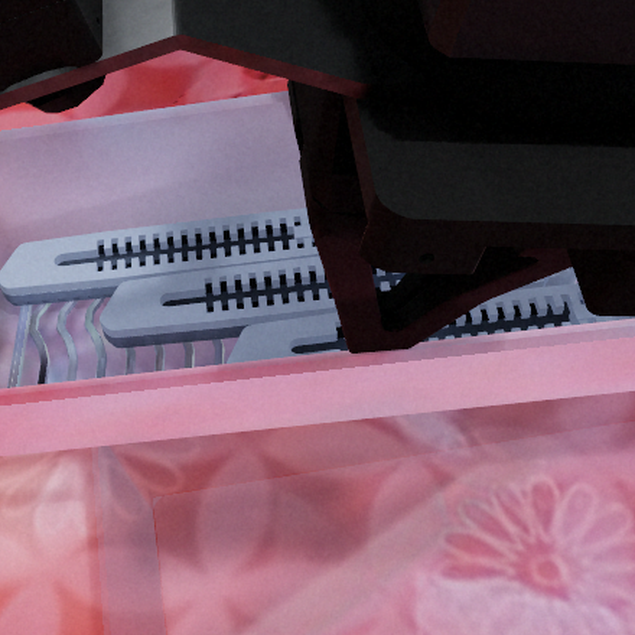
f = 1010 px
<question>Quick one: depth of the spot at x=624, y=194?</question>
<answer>~6.9 inches</answer>
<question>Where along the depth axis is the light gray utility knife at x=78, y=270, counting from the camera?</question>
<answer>~13.4 inches</answer>
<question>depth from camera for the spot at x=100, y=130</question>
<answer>~13.5 inches</answer>
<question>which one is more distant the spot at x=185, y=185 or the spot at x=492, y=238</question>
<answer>The spot at x=185, y=185</answer>
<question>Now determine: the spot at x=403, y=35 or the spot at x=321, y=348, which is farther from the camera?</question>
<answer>The spot at x=321, y=348</answer>
